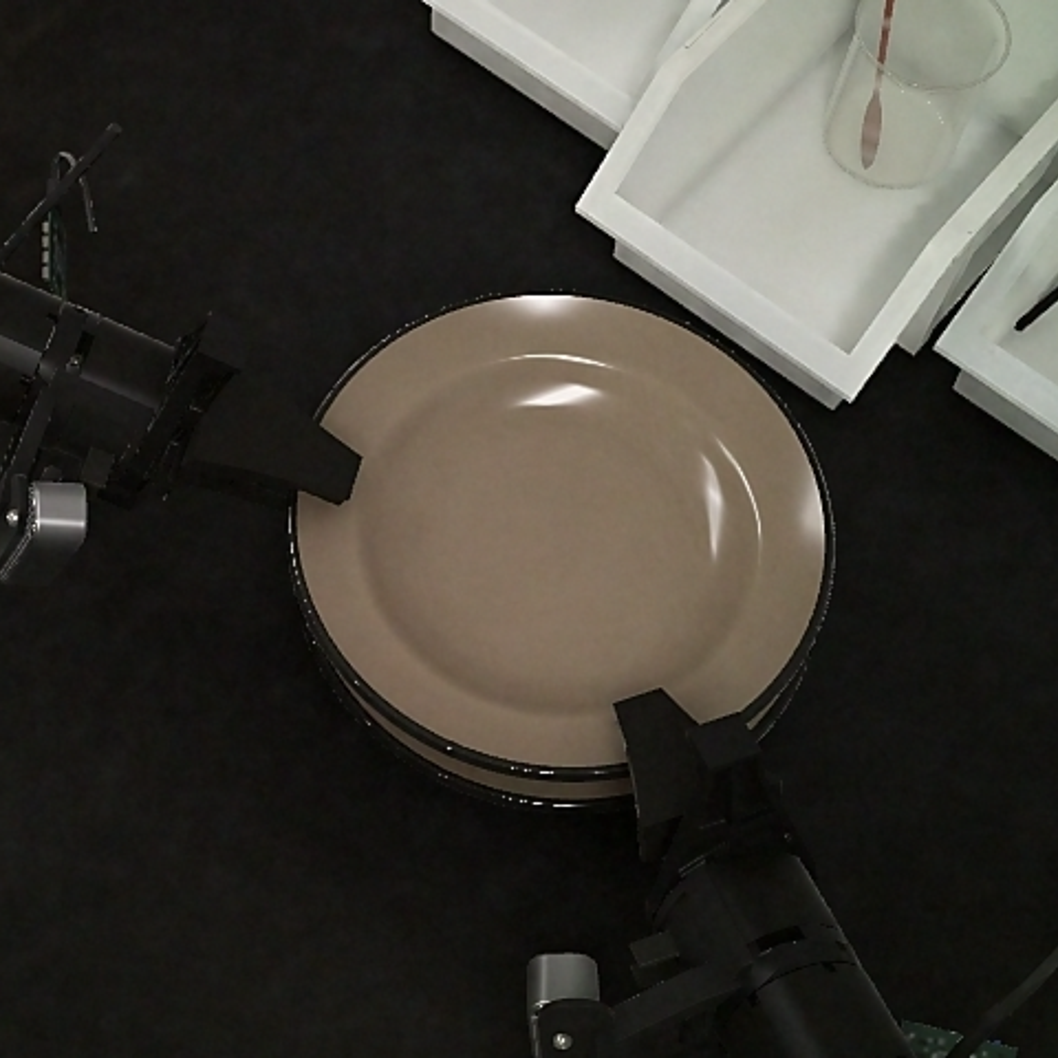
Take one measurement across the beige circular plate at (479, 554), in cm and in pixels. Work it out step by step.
Actual span ≈ 22.9 cm
Edges: (317, 641), (797, 424)
Span in pixels = √((797 − 317)² + (641 − 424)²) = 527 px
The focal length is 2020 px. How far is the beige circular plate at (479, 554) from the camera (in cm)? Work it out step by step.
Distance = focal length × actual span / span in pixels = 2020 × 22.9 / 527 = 87.8 cm
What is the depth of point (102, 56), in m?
1.073
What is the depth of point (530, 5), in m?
1.087
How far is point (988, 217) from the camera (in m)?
0.889
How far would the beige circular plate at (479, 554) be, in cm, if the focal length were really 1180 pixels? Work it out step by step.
Distance = focal length × actual span / span in pixels = 1180 × 22.9 / 527 = 51.3 cm
